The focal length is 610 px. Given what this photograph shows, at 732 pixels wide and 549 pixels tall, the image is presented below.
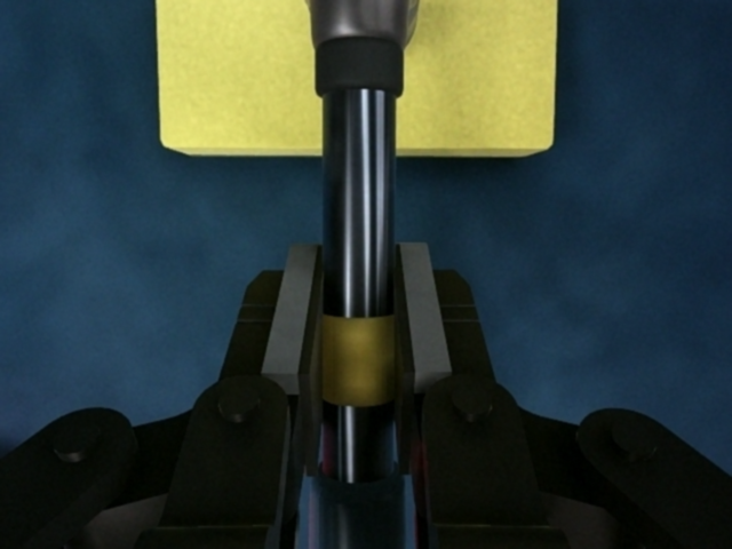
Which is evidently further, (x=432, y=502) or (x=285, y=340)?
(x=285, y=340)

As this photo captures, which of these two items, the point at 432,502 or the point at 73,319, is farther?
the point at 73,319

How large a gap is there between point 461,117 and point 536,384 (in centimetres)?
8.3

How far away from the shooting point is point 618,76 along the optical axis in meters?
0.174

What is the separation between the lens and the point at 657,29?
6.80 inches

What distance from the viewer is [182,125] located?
0.148 metres

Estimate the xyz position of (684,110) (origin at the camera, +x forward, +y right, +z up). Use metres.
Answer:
(0.175, 0.092, 0.047)

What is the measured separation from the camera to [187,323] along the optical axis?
0.589 ft

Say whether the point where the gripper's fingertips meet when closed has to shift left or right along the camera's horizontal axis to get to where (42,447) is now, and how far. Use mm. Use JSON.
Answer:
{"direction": "left", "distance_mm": 37}

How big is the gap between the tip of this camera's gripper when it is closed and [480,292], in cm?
7.4

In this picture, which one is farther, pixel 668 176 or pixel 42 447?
pixel 668 176

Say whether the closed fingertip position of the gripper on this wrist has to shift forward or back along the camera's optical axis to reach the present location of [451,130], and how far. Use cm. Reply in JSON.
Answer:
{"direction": "forward", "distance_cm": 3.5}

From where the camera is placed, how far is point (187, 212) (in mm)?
177

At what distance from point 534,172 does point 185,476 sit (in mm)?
139

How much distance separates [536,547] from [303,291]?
5.5 cm

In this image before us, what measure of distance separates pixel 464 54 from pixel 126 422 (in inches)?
4.54

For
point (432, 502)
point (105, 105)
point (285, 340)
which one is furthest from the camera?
point (105, 105)

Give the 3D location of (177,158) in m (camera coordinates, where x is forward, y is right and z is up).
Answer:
(0.175, -0.054, 0.034)

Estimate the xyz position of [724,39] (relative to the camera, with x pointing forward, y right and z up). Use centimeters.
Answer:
(17.3, 10.2, 6.7)

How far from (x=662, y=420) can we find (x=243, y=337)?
0.143 m

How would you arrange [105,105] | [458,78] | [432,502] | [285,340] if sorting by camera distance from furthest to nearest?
[105,105] > [458,78] > [285,340] > [432,502]

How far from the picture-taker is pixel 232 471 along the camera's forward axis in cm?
6.8

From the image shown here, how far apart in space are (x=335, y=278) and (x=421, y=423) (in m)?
0.031

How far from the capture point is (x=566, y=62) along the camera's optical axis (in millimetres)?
173

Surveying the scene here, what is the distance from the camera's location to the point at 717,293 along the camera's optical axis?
0.588 feet

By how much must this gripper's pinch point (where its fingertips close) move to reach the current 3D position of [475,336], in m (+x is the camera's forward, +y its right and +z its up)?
(-0.018, 0.018, -0.004)

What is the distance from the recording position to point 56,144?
0.175 meters
